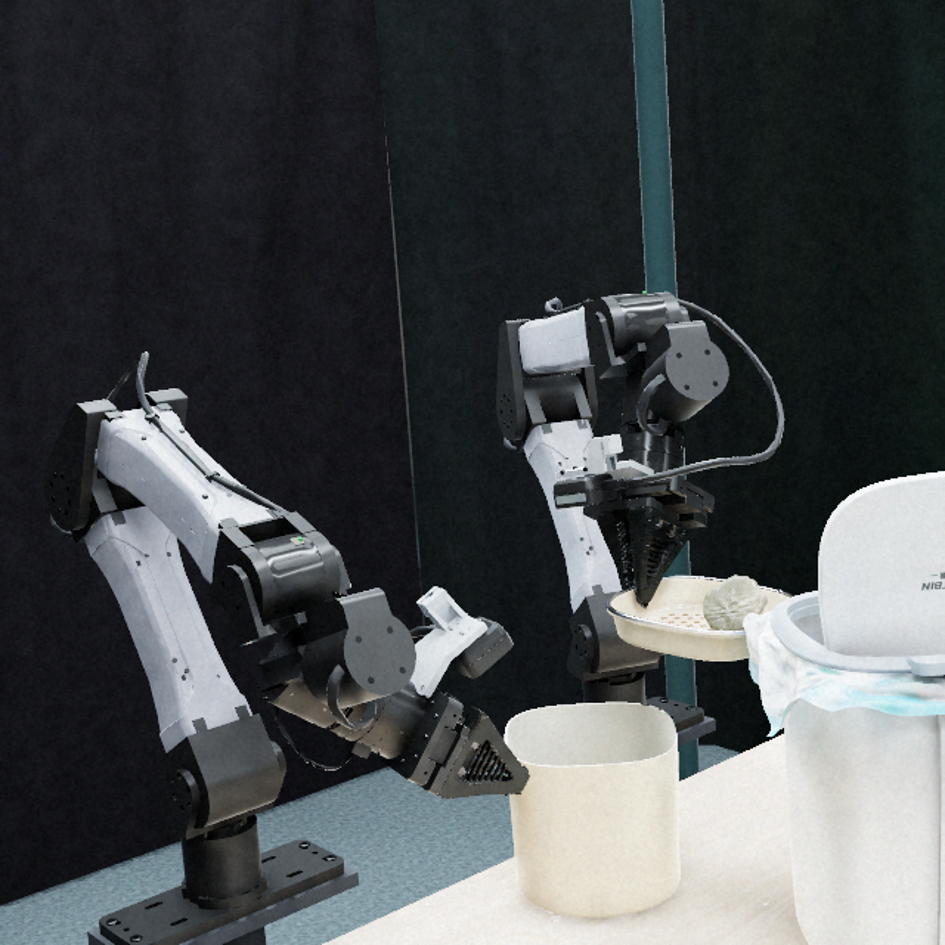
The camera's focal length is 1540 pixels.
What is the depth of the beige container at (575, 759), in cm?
121.9
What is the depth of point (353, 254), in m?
3.064
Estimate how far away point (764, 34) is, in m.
2.801
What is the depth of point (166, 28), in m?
2.783
